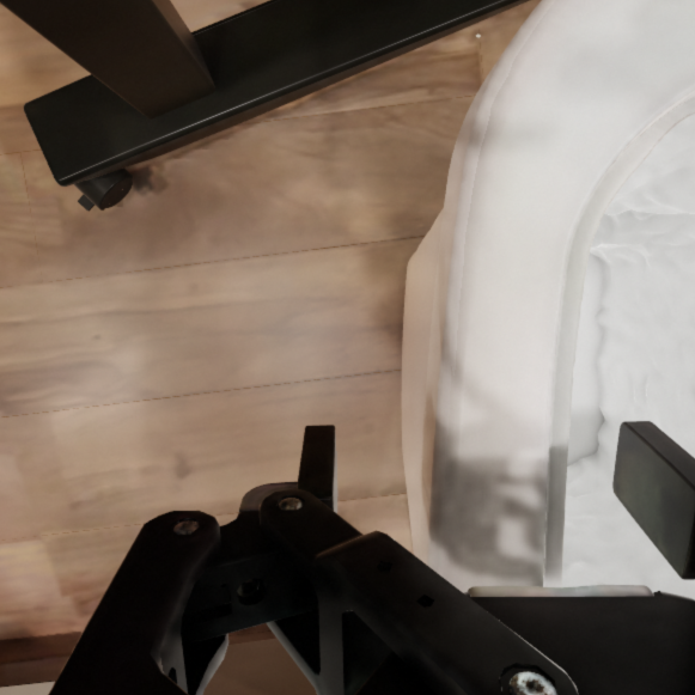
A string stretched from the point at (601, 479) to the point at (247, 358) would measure 420 mm.
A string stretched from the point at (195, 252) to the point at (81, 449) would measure 272 mm.
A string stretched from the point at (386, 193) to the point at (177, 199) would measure 240 mm.
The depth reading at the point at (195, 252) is 699 mm.
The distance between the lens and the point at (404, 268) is 700 mm.
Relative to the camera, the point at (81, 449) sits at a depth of 726 mm.
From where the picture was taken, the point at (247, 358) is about 713 mm away.
